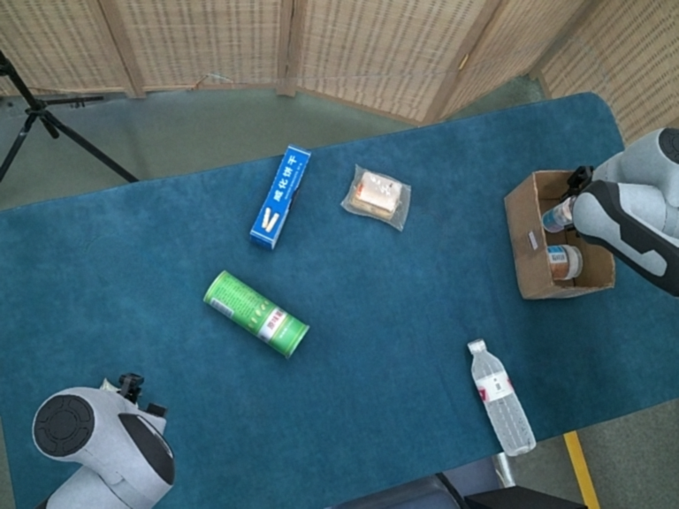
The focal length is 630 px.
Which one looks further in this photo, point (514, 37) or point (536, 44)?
point (536, 44)

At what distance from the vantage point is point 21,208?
3.974ft

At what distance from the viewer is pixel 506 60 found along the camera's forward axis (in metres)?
1.977

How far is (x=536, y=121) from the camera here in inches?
55.24

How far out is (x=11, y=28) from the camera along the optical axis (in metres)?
1.687

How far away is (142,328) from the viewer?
3.894 ft

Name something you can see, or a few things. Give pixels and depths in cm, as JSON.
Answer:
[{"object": "black stand", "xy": [45, 118], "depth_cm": 179.8}, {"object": "green chips can", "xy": [255, 317], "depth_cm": 114.9}, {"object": "bread", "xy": [382, 193], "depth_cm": 125.6}, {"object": "blue cookie box", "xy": [276, 216], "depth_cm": 122.2}, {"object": "small cylindrical container", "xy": [552, 220], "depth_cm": 127.6}, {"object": "clear water bottle", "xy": [500, 410], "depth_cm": 117.7}]

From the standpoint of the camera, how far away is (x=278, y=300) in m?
1.232

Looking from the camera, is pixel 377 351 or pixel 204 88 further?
pixel 204 88

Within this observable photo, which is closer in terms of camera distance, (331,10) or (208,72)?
(331,10)

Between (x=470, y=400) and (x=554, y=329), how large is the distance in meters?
0.236

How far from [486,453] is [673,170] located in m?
0.621

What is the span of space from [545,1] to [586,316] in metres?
0.874

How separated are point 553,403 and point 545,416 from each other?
0.105 ft

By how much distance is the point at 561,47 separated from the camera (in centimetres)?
211.0

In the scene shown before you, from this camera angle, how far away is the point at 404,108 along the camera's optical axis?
6.844ft

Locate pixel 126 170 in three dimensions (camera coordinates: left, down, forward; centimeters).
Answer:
(66.8, -26.3, 197.2)

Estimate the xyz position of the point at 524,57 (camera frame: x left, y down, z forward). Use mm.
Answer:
(-619, -657, 2096)
